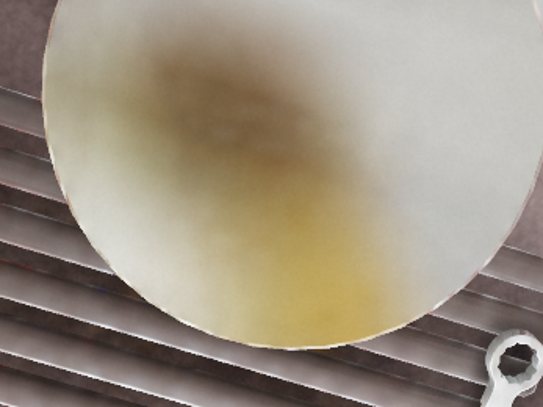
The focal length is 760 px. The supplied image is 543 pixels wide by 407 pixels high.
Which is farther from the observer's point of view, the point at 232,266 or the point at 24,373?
the point at 24,373

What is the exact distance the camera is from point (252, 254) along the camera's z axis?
155 millimetres

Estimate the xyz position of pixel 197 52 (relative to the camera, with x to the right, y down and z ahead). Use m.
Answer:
(-0.014, -0.029, 0.149)

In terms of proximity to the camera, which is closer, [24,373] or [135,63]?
[135,63]

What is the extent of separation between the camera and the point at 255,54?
0.149m

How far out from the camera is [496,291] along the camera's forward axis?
0.285 meters

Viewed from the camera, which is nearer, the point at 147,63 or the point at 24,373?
the point at 147,63

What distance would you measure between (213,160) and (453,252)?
51 mm

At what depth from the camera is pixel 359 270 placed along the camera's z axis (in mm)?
154

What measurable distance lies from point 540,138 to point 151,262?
0.081 m

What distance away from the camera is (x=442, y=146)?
150 mm

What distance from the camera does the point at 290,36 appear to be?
148mm

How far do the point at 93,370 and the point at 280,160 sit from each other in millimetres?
160

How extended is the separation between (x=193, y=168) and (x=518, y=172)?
0.212ft

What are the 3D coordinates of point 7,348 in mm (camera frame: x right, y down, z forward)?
(-95, 52, 279)

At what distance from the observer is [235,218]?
15.4 cm

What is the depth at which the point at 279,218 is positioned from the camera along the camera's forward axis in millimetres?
153

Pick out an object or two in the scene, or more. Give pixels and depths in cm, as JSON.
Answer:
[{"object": "silver wrench", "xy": [495, 395], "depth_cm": 26.9}]
